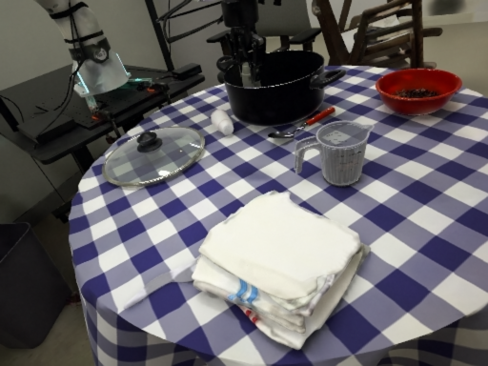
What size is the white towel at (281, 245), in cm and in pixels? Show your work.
Physical size ≈ 16.7 cm
Opposite edges: (232, 214), (334, 279)
Size in pixels = √((334 − 232)² + (279 − 214)²) = 121 px
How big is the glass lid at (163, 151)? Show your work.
Physical size ≈ 23.8 cm
Opposite edges: (106, 180), (200, 133)
Size in pixels = √((200 − 106)² + (180 − 133)²) = 105 px
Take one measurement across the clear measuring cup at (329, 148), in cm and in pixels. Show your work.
Physical size ≈ 10.8 cm
Opposite edges: (299, 140), (364, 158)
Size in pixels = √((364 − 299)² + (158 − 140)²) = 67 px
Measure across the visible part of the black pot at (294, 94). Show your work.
Physical size ≈ 24.3 cm
Opposite edges: (226, 93), (331, 83)
Size in pixels = √((331 − 226)² + (93 − 83)²) = 105 px
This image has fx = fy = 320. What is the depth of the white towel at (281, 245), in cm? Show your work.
Depth = focal length × physical size ÷ size in pixels = 320 × 16.7 ÷ 121 = 44.2 cm
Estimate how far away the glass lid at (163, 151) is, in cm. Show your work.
Depth = focal length × physical size ÷ size in pixels = 320 × 23.8 ÷ 105 = 72.5 cm
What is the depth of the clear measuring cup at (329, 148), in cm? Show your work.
Depth = focal length × physical size ÷ size in pixels = 320 × 10.8 ÷ 67 = 51.6 cm
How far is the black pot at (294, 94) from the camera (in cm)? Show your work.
Depth = focal length × physical size ÷ size in pixels = 320 × 24.3 ÷ 105 = 74.1 cm
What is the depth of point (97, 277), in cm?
48.3
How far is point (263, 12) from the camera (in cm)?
189.4
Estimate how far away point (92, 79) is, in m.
0.991
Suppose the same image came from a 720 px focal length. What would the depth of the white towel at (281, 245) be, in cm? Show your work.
Depth = focal length × physical size ÷ size in pixels = 720 × 16.7 ÷ 121 = 99.4 cm
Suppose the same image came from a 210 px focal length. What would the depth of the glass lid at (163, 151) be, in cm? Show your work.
Depth = focal length × physical size ÷ size in pixels = 210 × 23.8 ÷ 105 = 47.6 cm
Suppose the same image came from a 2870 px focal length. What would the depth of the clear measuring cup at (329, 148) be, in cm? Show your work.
Depth = focal length × physical size ÷ size in pixels = 2870 × 10.8 ÷ 67 = 462.6 cm
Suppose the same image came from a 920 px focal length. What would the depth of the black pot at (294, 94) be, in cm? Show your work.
Depth = focal length × physical size ÷ size in pixels = 920 × 24.3 ÷ 105 = 212.9 cm
